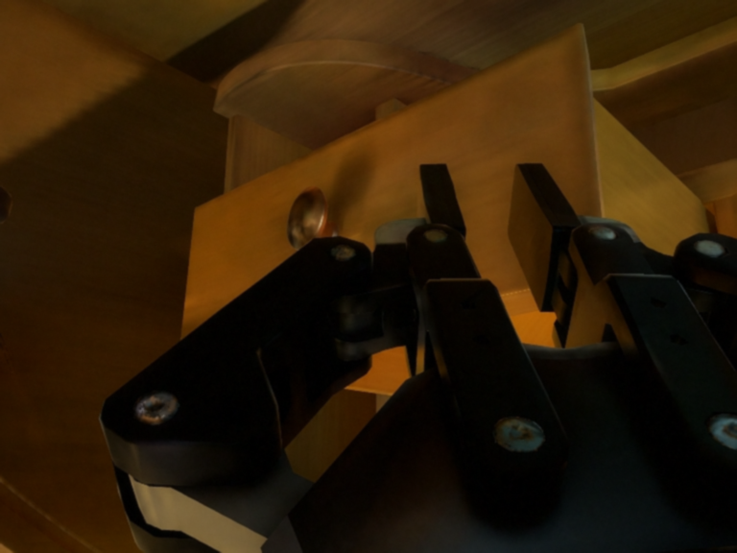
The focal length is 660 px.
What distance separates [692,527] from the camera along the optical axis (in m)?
0.07

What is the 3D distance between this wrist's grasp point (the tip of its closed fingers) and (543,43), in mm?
70

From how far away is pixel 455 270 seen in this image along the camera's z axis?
4.59 inches

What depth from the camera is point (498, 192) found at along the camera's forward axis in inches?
8.11

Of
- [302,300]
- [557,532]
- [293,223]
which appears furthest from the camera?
[293,223]

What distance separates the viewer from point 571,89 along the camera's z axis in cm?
19.7

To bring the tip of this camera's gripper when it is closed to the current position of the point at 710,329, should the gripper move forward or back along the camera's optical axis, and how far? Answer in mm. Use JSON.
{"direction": "back", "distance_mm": 43}

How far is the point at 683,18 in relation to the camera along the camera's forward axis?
0.43 metres

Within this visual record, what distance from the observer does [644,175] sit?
0.847 ft

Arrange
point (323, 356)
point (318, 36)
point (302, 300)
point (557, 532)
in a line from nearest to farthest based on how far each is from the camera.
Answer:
point (557, 532)
point (302, 300)
point (323, 356)
point (318, 36)

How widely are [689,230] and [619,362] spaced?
0.22 meters

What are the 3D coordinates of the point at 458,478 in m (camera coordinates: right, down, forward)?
(0.011, 0.024, 0.079)

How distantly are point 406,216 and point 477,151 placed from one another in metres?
0.03

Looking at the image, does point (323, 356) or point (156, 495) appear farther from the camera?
point (323, 356)

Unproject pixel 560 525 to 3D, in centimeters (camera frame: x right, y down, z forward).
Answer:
(2.2, 2.8, 7.4)

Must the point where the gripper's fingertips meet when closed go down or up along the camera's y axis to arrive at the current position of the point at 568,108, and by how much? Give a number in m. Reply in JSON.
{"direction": "up", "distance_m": 0.030}

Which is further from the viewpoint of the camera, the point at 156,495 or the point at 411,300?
the point at 411,300

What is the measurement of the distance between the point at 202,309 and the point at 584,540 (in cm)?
25.2

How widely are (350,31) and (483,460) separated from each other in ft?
1.34

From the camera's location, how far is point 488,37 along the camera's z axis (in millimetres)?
446

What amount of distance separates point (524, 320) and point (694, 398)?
310 millimetres

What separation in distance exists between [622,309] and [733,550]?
2.25 inches

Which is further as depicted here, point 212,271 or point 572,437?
point 212,271

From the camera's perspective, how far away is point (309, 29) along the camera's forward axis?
0.44 m

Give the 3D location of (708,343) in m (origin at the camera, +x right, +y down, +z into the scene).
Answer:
(0.048, 0.009, 0.092)

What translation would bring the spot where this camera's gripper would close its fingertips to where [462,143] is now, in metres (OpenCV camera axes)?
(0.003, -0.025, 0.048)

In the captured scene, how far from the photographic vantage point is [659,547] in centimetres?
7.1
